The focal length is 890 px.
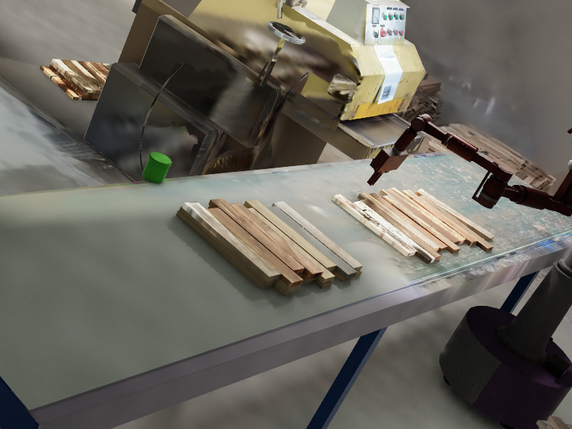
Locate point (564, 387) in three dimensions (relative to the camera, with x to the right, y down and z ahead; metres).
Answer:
(1.203, 0.750, 3.854)

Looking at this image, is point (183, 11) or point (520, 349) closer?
point (520, 349)

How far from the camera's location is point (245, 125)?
4223 mm

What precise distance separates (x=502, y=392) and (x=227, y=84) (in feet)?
6.186

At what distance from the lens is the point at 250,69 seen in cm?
422.4

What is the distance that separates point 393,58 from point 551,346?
1556 mm

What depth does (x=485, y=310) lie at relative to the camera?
13.743 ft

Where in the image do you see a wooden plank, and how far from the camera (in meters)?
(241, 248), 2.523 meters

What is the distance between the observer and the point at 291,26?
4.092 metres

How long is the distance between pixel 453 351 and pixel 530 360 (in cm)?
33.2

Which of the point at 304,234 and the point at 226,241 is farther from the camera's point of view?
the point at 304,234

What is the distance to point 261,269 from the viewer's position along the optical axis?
246.9cm

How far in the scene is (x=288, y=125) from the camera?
14.378ft

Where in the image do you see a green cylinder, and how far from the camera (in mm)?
[151,169], 2729 mm

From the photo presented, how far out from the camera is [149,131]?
4397 millimetres

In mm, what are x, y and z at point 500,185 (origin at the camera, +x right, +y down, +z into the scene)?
(783, -106, 3240)

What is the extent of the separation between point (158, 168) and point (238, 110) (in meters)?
1.550

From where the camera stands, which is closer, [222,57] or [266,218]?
[266,218]

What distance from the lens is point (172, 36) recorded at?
433.8 centimetres
